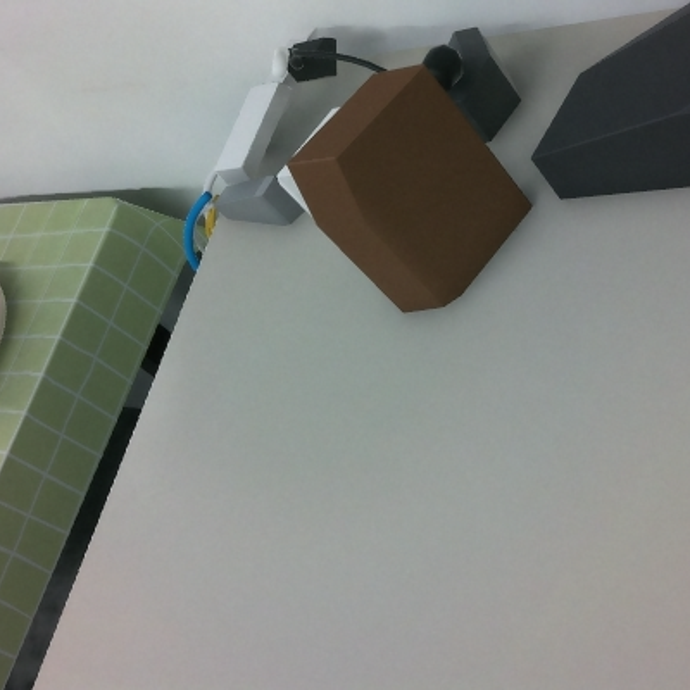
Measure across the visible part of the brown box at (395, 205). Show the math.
Real size ≈ 10.8 cm
Edges: (346, 255), (474, 127)
Size in pixels = √((474 - 346)² + (255 - 127)²) = 181 px
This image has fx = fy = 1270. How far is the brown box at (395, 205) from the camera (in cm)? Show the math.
Distance from the camera = focal length · real size / size in pixels = 1270 · 10.8 / 181 = 75.8 cm
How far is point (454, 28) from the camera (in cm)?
92.1
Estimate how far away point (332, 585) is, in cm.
75.0
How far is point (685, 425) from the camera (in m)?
0.67
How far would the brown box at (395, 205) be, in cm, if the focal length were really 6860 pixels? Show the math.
Distance from the camera = focal length · real size / size in pixels = 6860 · 10.8 / 181 = 409.3 cm
